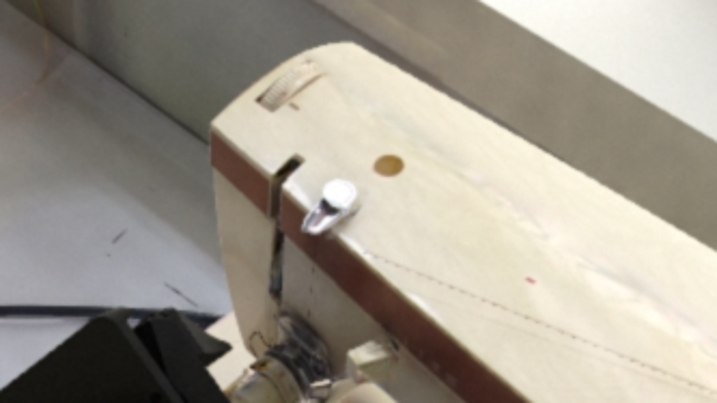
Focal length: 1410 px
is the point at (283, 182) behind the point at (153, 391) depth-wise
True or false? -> true
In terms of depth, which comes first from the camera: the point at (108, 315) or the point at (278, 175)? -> the point at (108, 315)
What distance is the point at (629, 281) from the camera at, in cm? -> About 46.7 centimetres.
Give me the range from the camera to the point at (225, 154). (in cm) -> 51.8 centimetres.
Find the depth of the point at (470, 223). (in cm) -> I'd estimate 48.0 centimetres.
